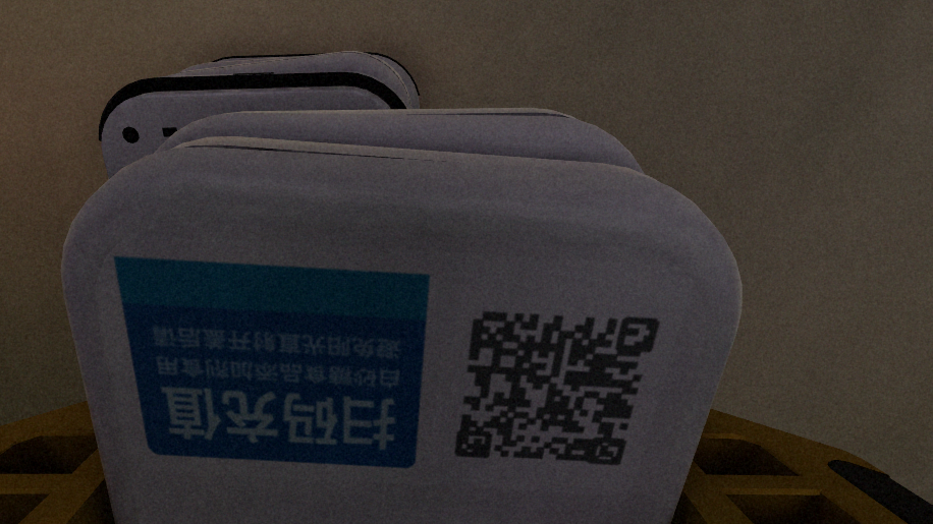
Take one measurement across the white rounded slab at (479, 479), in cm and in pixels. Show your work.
Actual size ≈ 5.6 cm
Edge pixels: (105, 479), (686, 479)
Apparent size = 686 - 105 = 581 px
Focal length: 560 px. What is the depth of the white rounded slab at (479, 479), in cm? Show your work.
Depth = focal length · actual size / apparent size = 560 · 5.6 / 581 = 5.4 cm
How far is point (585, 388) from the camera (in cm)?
4.9
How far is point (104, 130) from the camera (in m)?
0.101
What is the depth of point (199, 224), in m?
0.043
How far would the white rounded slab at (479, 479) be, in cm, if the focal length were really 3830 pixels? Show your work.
Depth = focal length · actual size / apparent size = 3830 · 5.6 / 581 = 36.9 cm
